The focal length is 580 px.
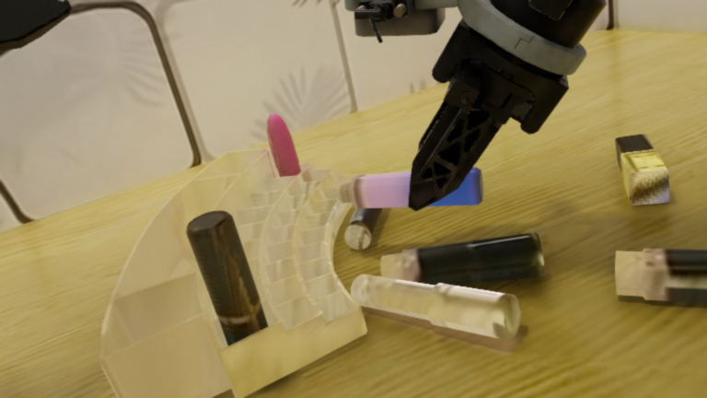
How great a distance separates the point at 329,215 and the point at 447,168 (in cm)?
12.6

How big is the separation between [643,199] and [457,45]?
15.6 cm

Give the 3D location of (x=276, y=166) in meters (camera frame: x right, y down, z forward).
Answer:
(-0.062, -0.026, 0.462)

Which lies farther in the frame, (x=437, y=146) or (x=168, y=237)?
(x=168, y=237)

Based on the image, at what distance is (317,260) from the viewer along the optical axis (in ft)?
1.130

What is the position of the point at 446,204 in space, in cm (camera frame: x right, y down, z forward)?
(5.3, 0.3, 33.2)

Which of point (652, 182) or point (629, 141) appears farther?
point (629, 141)

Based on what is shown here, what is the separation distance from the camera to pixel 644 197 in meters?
0.342

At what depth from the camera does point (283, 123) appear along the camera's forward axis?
0.451 m

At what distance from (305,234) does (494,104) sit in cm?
16.4

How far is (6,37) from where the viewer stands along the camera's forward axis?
0.876 ft

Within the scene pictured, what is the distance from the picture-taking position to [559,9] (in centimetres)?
24.6

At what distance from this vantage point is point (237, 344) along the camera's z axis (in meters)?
0.261

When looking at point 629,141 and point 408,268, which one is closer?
point 408,268

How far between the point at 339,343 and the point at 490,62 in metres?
0.154

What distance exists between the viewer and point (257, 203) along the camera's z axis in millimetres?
441

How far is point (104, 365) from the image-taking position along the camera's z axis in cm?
25.0
